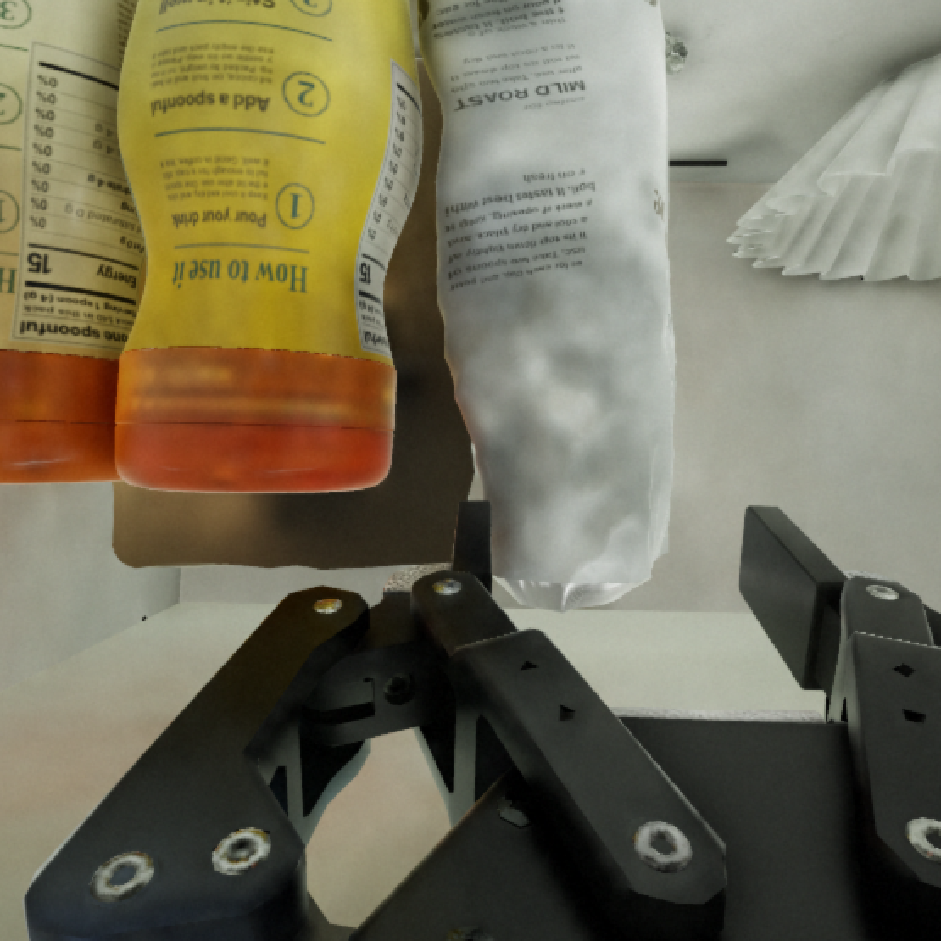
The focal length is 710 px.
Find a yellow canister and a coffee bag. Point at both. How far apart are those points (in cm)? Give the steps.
Yellow canister: pixel (250, 178), depth ≈ 17.3 cm
Coffee bag: pixel (523, 244), depth ≈ 19.1 cm
Offset across the image ≈ 6.8 cm
Depth offset = 19.1 - 17.3 = 1.8 cm
Straight-line distance = √(offset across the image² + depth offset²) = √(6.8² + 1.8²) = 7.0 cm
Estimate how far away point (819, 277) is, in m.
0.416
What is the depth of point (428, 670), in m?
0.113
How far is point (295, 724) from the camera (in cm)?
9.3
